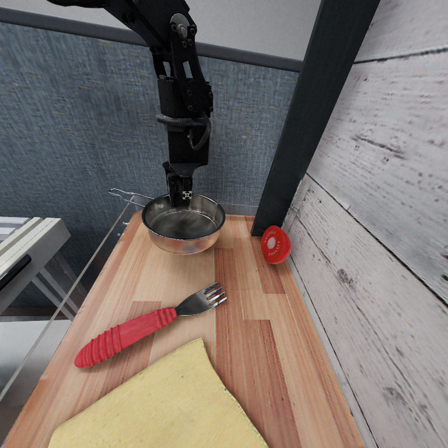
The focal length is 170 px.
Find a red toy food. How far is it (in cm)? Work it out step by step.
Location: (275, 248)
Endpoints: (271, 225), (280, 263)
Size in the image = √((280 - 271)² + (263 - 225)²) = 39 px
Actual size ≈ 5.9 cm
Distance from the camera = focal length · actual size / size in the image = 170 · 5.9 / 39 = 25.7 cm
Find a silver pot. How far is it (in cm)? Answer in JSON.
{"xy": [191, 233], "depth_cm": 23.0}
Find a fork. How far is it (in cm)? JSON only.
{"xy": [100, 345], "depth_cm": 14.7}
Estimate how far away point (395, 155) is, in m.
0.122
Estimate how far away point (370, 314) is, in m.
0.133
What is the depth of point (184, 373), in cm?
14.5
